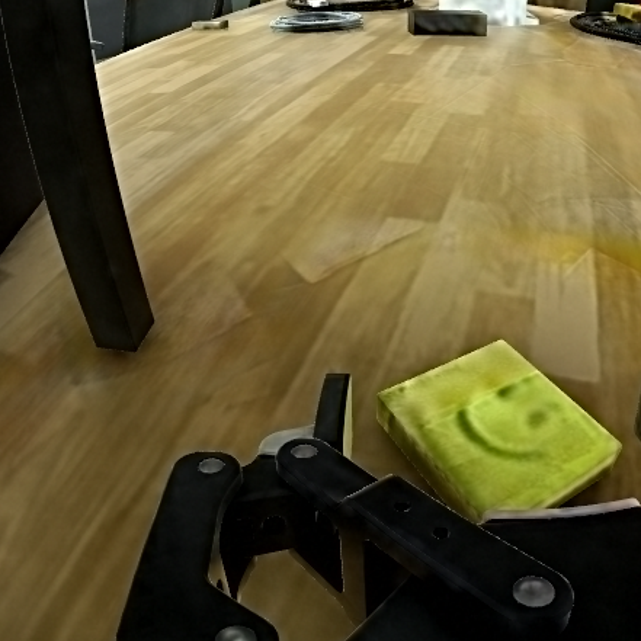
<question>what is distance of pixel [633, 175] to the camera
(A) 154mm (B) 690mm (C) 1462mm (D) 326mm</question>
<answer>D</answer>
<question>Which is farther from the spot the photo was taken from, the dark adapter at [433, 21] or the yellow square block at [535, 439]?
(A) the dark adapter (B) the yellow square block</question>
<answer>A</answer>
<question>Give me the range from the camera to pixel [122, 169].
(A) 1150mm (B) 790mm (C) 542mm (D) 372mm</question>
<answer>D</answer>
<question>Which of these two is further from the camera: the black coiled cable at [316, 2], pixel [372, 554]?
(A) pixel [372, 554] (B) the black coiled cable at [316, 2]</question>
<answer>B</answer>
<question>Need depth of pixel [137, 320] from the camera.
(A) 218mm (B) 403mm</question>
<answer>A</answer>
